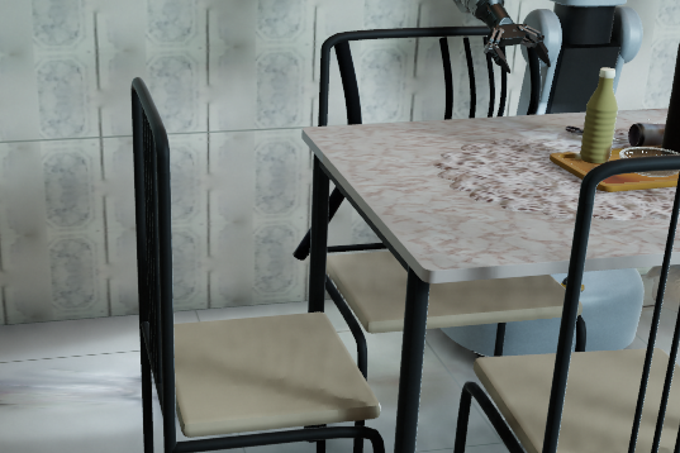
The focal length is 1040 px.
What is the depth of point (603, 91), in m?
1.999
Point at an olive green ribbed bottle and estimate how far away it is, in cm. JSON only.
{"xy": [599, 141], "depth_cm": 202.2}
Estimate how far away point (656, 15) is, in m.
3.091
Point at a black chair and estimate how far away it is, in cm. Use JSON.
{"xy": [276, 385], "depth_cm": 191.9}
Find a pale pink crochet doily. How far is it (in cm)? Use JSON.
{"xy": [497, 173], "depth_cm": 200.2}
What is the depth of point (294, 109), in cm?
298.7
